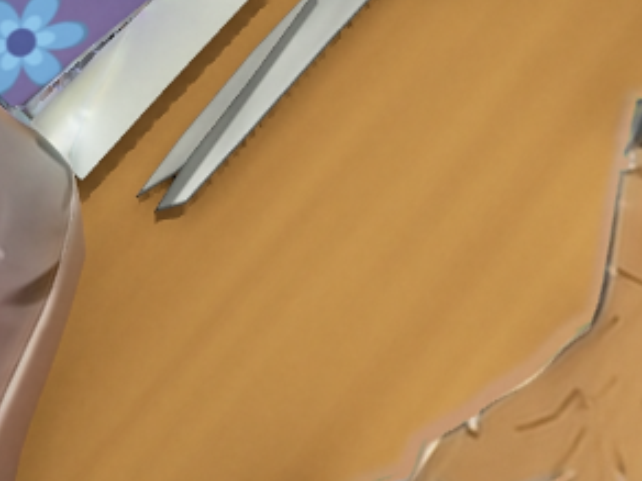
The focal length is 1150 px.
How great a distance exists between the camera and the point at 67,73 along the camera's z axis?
1.325 feet

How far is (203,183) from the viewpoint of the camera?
38.3 centimetres

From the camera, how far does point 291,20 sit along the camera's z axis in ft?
1.348

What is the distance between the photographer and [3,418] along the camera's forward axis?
1.026ft

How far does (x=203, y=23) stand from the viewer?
0.387m

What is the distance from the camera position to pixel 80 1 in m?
0.410

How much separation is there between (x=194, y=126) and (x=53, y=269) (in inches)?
3.72

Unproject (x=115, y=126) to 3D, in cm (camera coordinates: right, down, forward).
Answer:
(-6.5, -3.6, 37.7)

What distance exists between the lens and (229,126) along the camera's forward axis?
0.391m

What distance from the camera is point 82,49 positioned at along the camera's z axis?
0.399 m

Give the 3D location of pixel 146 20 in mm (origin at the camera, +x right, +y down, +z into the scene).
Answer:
(-56, -71, 382)

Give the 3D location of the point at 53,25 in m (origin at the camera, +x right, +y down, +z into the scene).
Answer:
(-0.090, -0.074, 0.407)

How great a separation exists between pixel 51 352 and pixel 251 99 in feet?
0.360

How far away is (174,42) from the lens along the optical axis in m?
0.384
